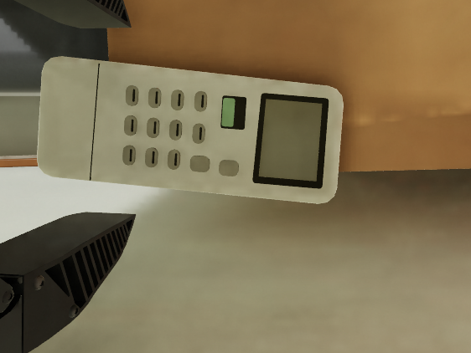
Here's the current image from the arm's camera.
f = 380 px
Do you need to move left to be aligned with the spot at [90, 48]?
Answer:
Yes
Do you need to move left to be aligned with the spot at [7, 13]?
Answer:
Yes
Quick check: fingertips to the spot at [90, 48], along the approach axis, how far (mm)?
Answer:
271 mm
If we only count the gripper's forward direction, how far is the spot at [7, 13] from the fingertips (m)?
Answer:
0.247 m
